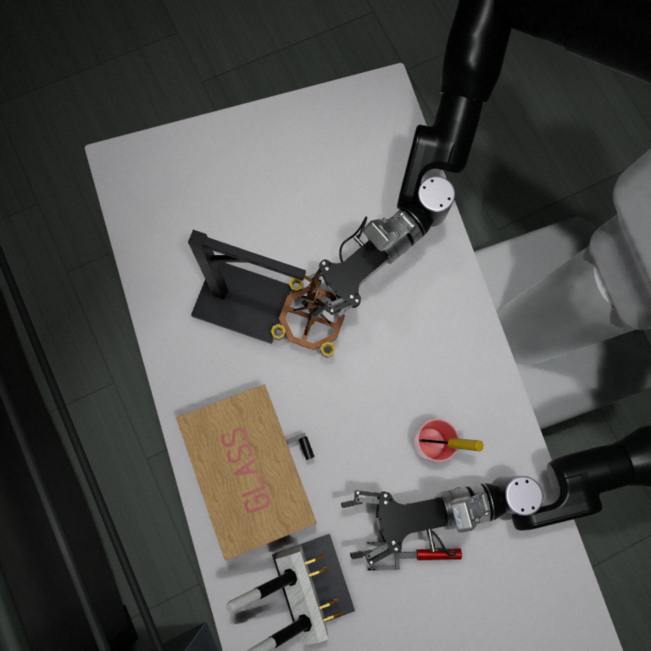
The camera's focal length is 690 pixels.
the stick at 231,604 or the chandelier at 283,328 farther away = chandelier
the spot at pixel 215,236 z distance from camera (centimeters) = 126
distance the chandelier at 283,328 to the rack at 325,578 (centimeters) = 41
the case at 228,475 distance from lens (centimeters) = 105
